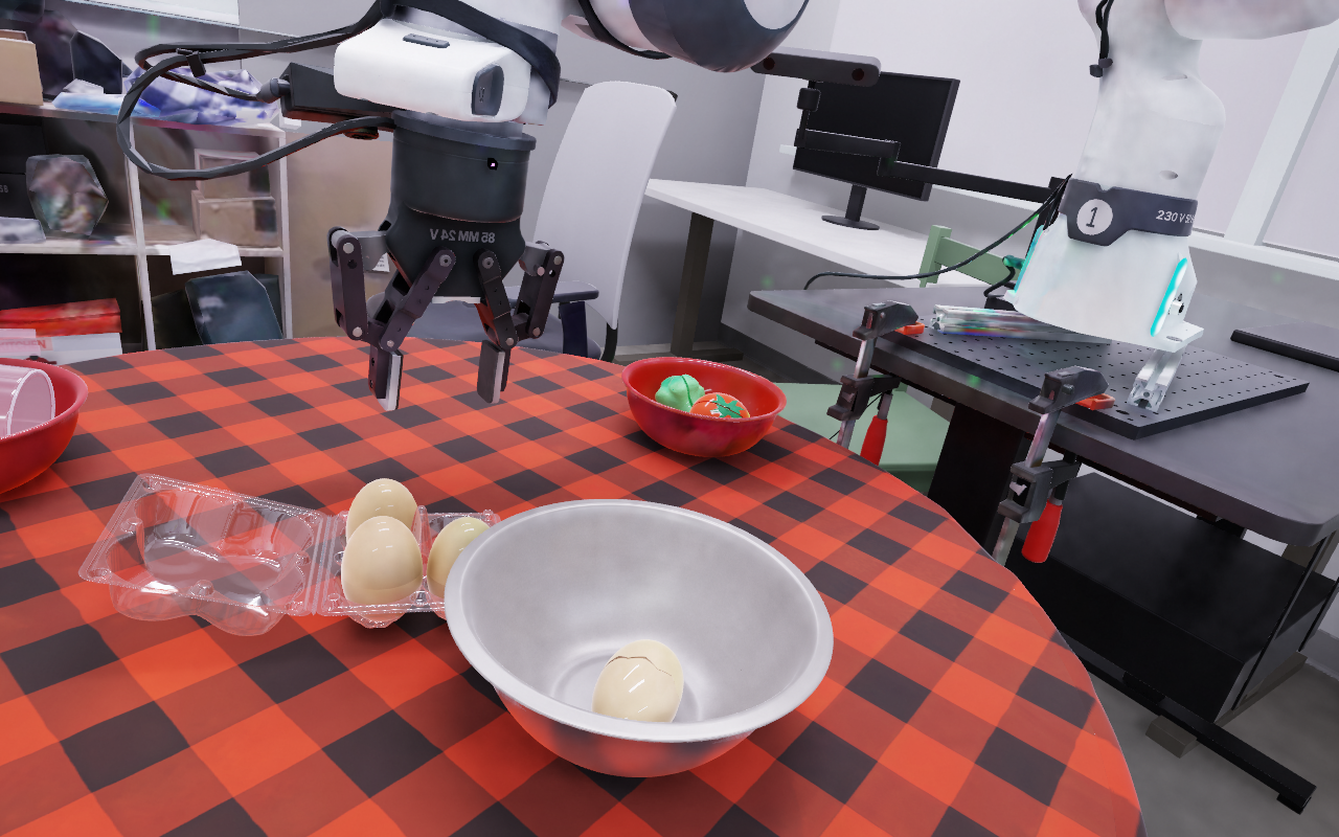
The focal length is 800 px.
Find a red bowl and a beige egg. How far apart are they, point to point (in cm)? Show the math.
Red bowl: pixel (755, 394), depth ≈ 82.2 cm
Beige egg: pixel (382, 570), depth ≈ 43.9 cm
Difference in the image plane ≈ 27.0 cm
Depth difference = 82.2 - 43.9 = 38.3 cm
Distance = √(difference in the image plane² + depth difference²) = √(27.0² + 38.3²) = 46.9 cm
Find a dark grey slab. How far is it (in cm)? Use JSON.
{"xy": [1319, 340], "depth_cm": 120.7}
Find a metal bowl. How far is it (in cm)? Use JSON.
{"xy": [765, 625], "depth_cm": 45.4}
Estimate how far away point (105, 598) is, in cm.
45.5
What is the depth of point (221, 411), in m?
0.690
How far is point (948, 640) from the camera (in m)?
0.541
